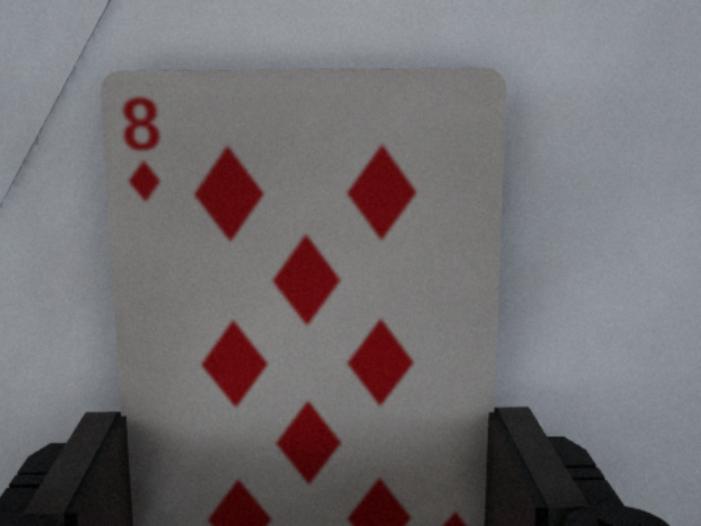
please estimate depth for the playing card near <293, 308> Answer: It's roughly 14.4 cm from the lens.
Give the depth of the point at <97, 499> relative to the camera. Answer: Approximately 12.8 cm.
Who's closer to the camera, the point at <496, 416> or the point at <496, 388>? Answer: the point at <496, 416>
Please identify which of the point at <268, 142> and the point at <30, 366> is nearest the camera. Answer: The point at <268, 142>.
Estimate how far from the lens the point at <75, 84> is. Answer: The camera is 16.6 cm from the point at <75, 84>.
